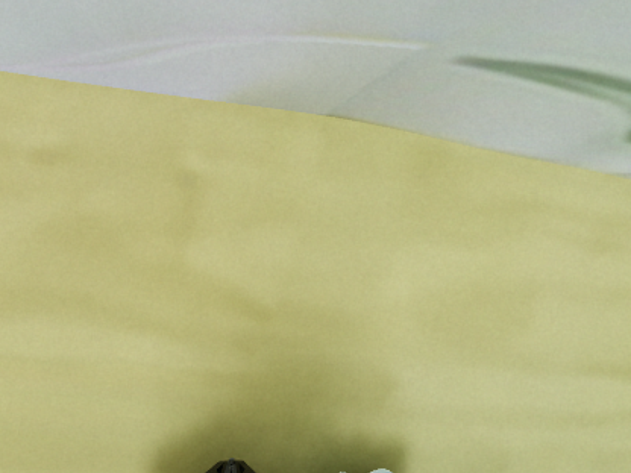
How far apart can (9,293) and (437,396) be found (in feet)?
0.482

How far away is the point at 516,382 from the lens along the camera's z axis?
17.3 cm

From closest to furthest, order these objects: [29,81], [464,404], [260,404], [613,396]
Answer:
[29,81], [260,404], [464,404], [613,396]

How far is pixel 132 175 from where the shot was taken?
126mm

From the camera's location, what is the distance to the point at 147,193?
0.419 ft

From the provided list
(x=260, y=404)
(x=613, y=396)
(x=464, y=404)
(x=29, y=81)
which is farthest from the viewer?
(x=613, y=396)

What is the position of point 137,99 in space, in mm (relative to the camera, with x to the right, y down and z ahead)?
(-53, -40, 126)

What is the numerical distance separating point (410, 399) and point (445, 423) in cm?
1.8

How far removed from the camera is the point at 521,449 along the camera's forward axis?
0.574ft

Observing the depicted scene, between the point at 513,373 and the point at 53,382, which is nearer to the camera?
the point at 53,382

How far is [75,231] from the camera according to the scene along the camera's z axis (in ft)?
0.398

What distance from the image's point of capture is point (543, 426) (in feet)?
0.584

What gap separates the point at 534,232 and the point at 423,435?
8.4 cm

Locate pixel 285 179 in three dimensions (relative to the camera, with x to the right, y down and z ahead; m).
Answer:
(-0.010, -0.018, 0.142)

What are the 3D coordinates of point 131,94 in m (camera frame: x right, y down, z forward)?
(-0.055, -0.042, 0.126)

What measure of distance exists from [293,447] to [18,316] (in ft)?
0.322

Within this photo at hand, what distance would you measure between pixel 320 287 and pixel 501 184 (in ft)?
0.247

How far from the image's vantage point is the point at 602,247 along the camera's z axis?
183mm

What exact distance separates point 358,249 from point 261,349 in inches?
1.84

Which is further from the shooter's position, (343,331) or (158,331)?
(343,331)

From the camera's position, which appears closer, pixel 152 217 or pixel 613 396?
pixel 152 217

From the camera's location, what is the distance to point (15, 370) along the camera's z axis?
0.116 metres

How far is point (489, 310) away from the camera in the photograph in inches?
6.61
